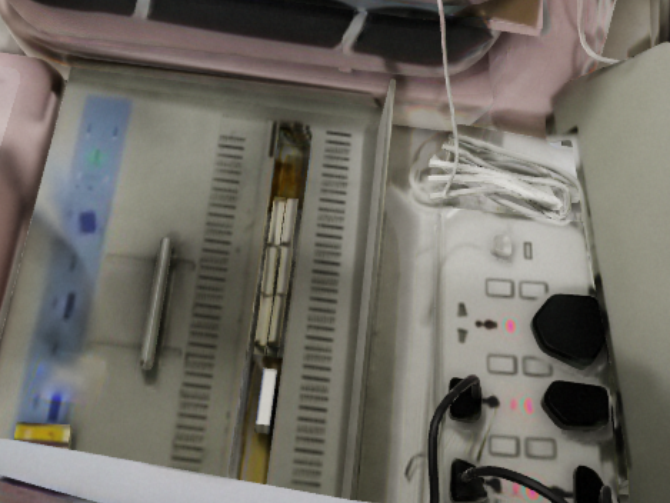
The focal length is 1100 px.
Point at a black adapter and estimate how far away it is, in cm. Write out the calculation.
Pixel: (583, 415)
Edge pixels: (540, 403), (608, 408)
Span in pixels = √((608 − 540)² + (408 − 403)²) = 68 px
True span ≈ 4.5 cm
Distance = focal length × true span / span in pixels = 1100 × 4.5 / 68 = 72.8 cm
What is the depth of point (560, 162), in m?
0.857
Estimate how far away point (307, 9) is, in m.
0.809
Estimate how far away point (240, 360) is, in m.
0.744
